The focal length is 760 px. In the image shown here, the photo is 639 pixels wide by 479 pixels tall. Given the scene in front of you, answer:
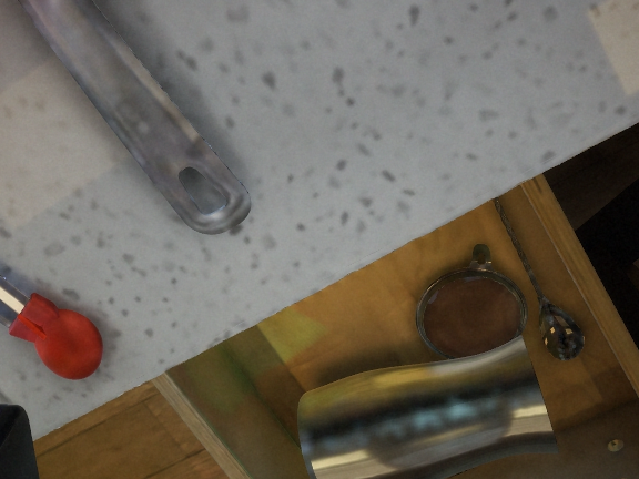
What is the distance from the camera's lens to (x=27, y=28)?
0.178 m

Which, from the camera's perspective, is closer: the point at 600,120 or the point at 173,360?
the point at 600,120

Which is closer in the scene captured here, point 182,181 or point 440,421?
point 182,181

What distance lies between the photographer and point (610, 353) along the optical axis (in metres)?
0.550

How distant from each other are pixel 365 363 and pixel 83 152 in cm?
40.2

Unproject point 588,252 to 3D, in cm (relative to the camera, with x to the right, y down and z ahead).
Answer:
(34.8, 1.7, 100.1)

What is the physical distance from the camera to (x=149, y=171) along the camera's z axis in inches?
7.22

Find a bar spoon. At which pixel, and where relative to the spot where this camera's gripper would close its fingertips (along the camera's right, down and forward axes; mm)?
(567, 339), offset (166, 47, 441)

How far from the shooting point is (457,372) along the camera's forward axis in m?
0.506

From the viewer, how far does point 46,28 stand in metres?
0.166

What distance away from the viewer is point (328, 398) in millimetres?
519

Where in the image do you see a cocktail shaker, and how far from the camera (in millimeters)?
(501, 406), 486 millimeters

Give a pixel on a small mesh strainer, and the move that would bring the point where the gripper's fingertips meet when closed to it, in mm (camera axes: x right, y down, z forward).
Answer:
(496, 312), offset (113, 26, 422)

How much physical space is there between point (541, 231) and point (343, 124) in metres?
0.363

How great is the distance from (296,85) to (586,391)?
45.7cm

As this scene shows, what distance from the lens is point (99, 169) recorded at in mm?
191

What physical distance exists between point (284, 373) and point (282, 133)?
0.407m

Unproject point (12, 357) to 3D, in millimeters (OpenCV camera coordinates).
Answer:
(-87, 34, 214)

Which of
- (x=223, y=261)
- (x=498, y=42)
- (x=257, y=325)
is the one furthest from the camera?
(x=257, y=325)

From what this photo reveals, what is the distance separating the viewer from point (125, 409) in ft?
4.392
